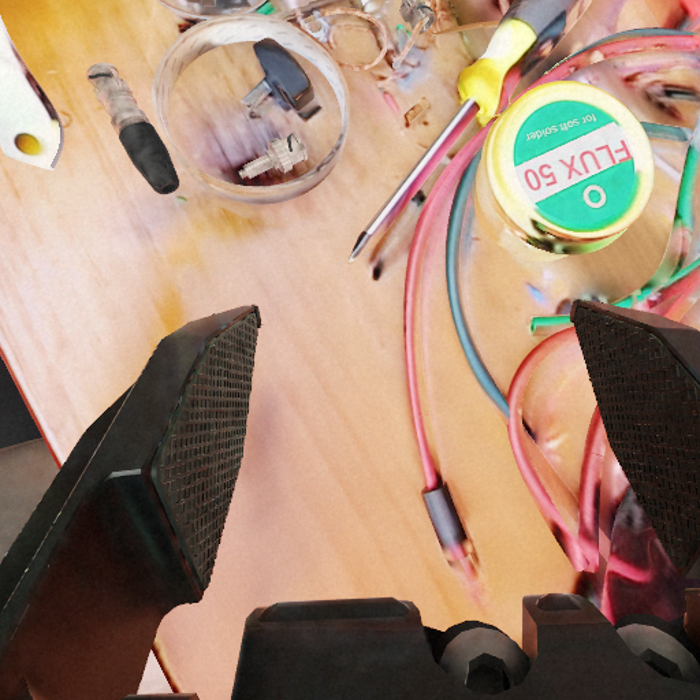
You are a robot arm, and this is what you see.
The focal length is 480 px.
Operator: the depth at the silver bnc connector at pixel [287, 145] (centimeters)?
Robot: 21.0 cm.
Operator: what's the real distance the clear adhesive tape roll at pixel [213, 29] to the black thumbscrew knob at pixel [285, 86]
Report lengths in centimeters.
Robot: 3.9 cm.
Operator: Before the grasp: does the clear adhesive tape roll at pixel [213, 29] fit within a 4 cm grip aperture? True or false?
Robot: False.
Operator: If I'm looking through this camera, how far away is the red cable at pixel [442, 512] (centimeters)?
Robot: 19.8 cm.
